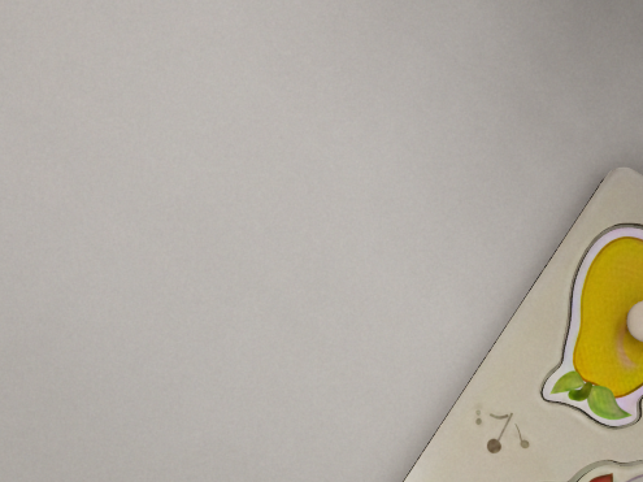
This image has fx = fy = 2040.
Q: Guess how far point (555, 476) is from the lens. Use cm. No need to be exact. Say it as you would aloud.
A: sixty-two centimetres
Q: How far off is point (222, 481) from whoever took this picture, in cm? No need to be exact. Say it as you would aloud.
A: sixty-three centimetres
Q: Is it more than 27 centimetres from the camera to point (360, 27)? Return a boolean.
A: true
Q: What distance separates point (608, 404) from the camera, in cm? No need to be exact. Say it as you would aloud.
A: sixty-three centimetres
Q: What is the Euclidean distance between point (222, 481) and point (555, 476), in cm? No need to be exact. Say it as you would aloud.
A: ten centimetres
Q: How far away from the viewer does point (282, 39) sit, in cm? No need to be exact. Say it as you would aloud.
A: sixty-five centimetres
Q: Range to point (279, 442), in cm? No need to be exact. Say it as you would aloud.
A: sixty-three centimetres
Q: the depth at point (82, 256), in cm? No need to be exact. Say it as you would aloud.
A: sixty-three centimetres
